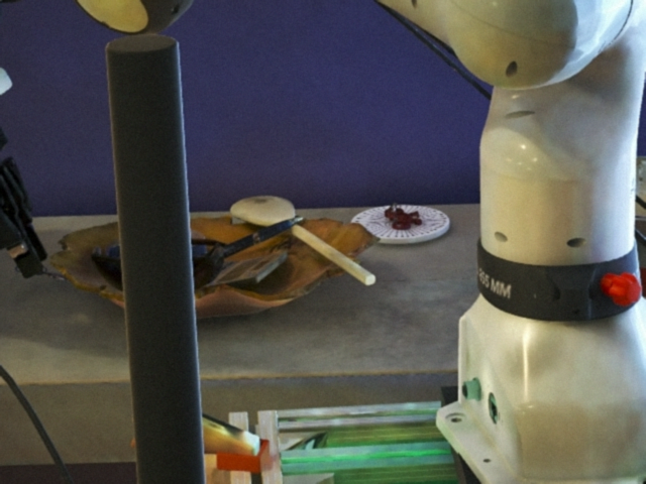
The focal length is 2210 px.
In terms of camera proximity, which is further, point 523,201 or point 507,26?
point 523,201

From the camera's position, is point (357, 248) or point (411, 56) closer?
point (357, 248)

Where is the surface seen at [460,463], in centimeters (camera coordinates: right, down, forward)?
(10.0, 16.1, 160.9)

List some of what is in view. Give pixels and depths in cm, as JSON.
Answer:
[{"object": "dark pen", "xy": [256, 239], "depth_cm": 214.6}, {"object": "wooden spoon", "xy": [283, 209], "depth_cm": 223.7}]

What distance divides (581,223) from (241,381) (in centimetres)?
50.3

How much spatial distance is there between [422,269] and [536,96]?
0.625 m

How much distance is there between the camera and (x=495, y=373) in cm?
159.0

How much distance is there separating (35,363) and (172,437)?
1089 mm

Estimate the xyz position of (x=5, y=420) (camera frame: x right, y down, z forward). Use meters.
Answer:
(-0.287, 0.162, 1.997)

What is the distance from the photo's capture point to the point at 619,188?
157.8cm

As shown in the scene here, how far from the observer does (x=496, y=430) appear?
1605mm

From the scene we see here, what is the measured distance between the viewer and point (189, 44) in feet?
7.688

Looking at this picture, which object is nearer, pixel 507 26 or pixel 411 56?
pixel 507 26

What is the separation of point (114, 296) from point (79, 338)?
68 mm

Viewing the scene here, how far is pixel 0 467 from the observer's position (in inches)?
99.05

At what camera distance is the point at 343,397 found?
1.985 metres

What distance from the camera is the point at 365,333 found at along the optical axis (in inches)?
81.11

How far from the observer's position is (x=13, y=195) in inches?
85.43
